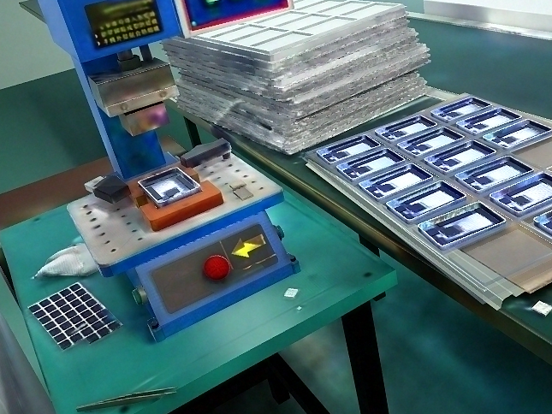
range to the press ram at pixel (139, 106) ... 0.82 m
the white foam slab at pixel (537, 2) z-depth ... 1.57 m
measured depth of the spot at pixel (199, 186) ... 0.87 m
